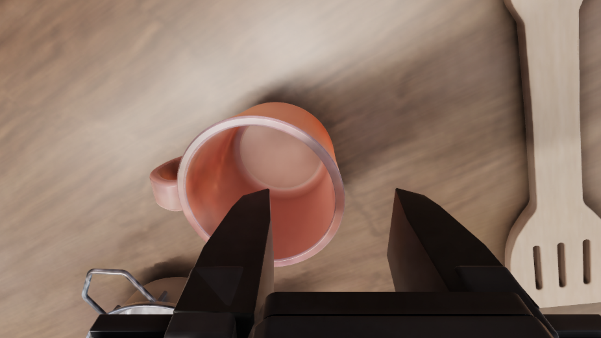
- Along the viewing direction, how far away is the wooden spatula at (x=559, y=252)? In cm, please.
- roughly 15.5 cm
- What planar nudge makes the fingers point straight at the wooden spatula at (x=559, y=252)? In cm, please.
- 10.5 cm to the right, then 3.9 cm down
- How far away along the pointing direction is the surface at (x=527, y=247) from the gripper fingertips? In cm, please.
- roughly 3.6 cm
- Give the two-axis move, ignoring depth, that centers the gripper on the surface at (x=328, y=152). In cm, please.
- 0.1 cm to the left, then 1.8 cm up
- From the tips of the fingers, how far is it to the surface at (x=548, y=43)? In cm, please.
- roughly 10.0 cm
